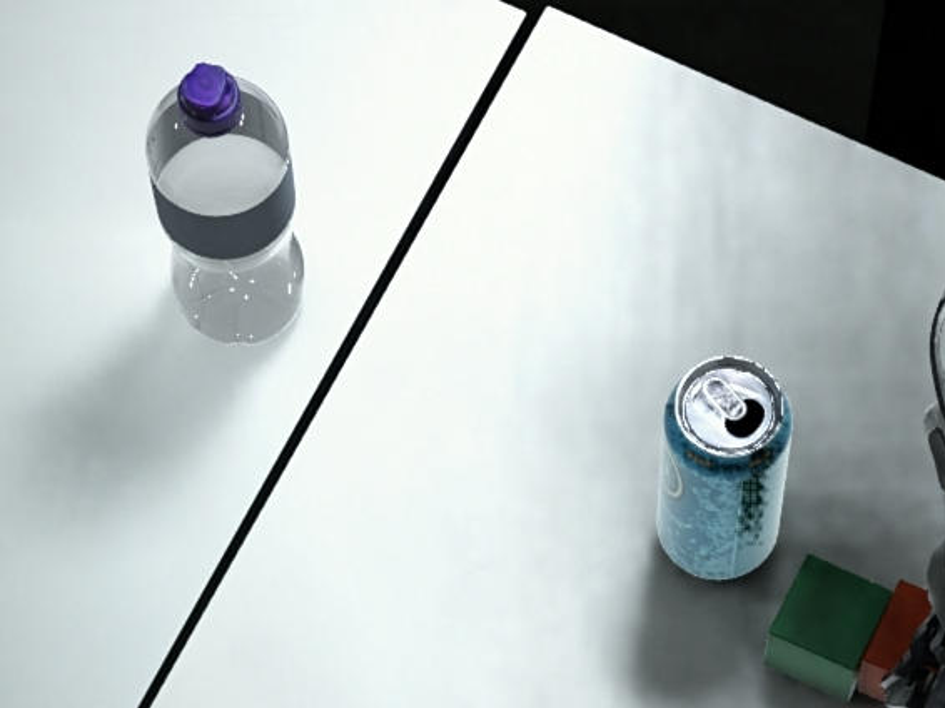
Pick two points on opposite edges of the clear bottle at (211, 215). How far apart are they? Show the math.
True span ≈ 7.0 cm
Edges: (160, 225), (295, 200)
Span in the image = √((295 − 160)² + (225 − 200)²) = 137 px
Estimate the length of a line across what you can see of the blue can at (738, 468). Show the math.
True span ≈ 6.5 cm
Edges: (659, 463), (786, 472)
Span in the image = √((786 − 659)² + (472 − 463)²) = 127 px
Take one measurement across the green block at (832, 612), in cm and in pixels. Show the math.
True span ≈ 6.6 cm
Edges: (802, 681), (851, 572)
Span in the image = √((851 − 802)² + (681 − 572)²) = 120 px
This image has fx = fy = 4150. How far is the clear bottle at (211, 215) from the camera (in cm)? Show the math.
Distance = focal length × true span ÷ span in the image = 4150 × 7.0 ÷ 137 = 212.0 cm
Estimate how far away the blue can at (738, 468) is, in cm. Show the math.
Distance = focal length × true span ÷ span in the image = 4150 × 6.5 ÷ 127 = 212.4 cm
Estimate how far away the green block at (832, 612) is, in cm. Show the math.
Distance = focal length × true span ÷ span in the image = 4150 × 6.6 ÷ 120 = 228.2 cm
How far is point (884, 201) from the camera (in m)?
2.288
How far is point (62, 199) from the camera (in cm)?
227.8
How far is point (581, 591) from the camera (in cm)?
219.7
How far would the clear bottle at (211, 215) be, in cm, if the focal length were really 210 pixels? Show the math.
Distance = focal length × true span ÷ span in the image = 210 × 7.0 ÷ 137 = 10.7 cm
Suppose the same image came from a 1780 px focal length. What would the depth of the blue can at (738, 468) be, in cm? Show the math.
Distance = focal length × true span ÷ span in the image = 1780 × 6.5 ÷ 127 = 91.1 cm
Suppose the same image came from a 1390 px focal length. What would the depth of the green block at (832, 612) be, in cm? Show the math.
Distance = focal length × true span ÷ span in the image = 1390 × 6.6 ÷ 120 = 76.5 cm
